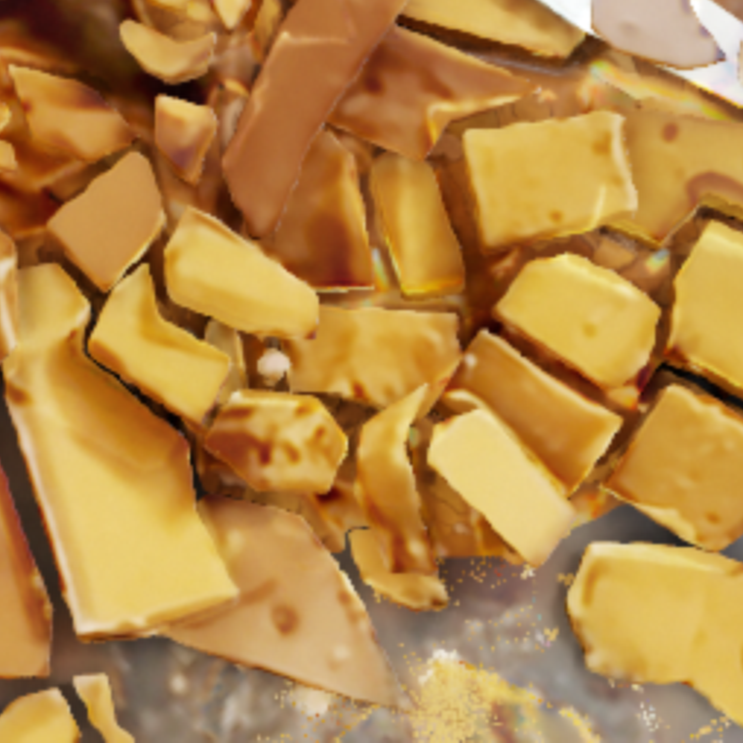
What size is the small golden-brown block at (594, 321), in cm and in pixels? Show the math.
Actual size: about 5.1 cm
Opposite edges: (518, 271), (649, 357)
Size in the image = sqrt((649 - 518)^2 + (357 - 271)^2) = 157 px
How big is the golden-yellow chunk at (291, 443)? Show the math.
Actual size: about 4.6 cm
Opposite edges: (205, 434), (347, 449)
Size in the image = sqrt((347 - 205)^2 + (449 - 434)^2) = 143 px
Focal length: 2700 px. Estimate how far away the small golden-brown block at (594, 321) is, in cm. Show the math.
Depth = focal length * actual size / size in the image = 2700 * 5.1 / 157 = 87.7 cm
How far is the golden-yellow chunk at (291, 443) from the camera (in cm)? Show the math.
Depth = focal length * actual size / size in the image = 2700 * 4.6 / 143 = 86.9 cm
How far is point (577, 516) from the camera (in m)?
0.883
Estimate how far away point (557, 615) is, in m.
0.878
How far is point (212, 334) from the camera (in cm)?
88.4
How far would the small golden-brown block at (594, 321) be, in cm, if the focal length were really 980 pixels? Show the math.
Depth = focal length * actual size / size in the image = 980 * 5.1 / 157 = 31.8 cm
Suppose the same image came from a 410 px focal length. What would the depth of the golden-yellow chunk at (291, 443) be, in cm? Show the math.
Depth = focal length * actual size / size in the image = 410 * 4.6 / 143 = 13.2 cm
